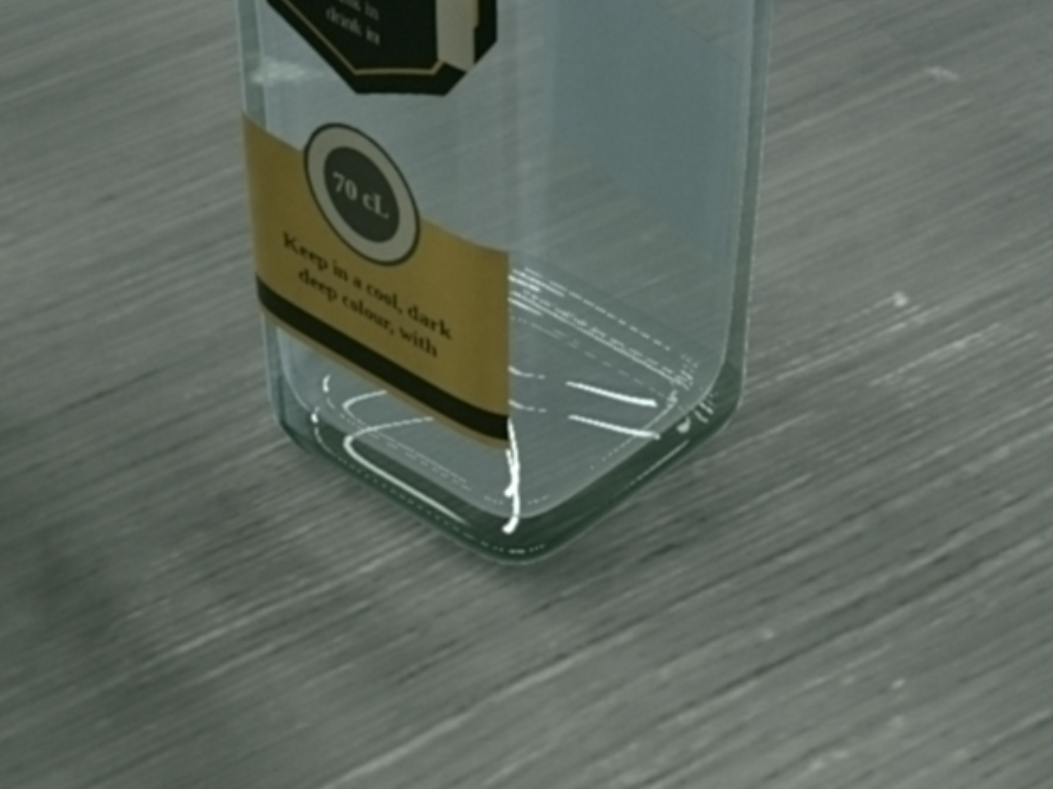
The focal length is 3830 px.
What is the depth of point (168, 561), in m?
0.599
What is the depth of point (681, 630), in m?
0.588
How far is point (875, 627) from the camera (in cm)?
58.9
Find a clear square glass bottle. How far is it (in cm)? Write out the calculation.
Pixel: (533, 52)
Edges: (243, 146), (762, 146)
Span in pixels = 762 - 243 = 519 px
Actual span ≈ 7.9 cm
Depth = focal length · actual span / span in pixels = 3830 · 7.9 / 519 = 58.3 cm
